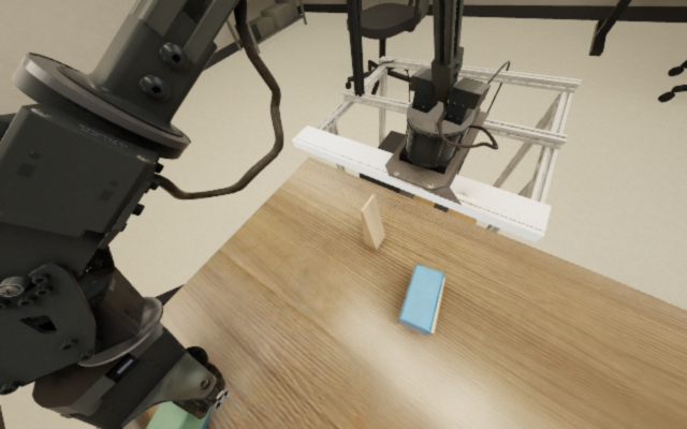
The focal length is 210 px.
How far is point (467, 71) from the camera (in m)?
0.55
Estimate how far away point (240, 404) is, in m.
0.23
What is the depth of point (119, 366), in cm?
12.2
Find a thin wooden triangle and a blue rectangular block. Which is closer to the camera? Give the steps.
Thin wooden triangle: pixel (370, 226), depth ≈ 26.1 cm
Blue rectangular block: pixel (412, 315), depth ≈ 19.9 cm
Comparison: 19.9 < 26.1
Closer to the camera: blue rectangular block
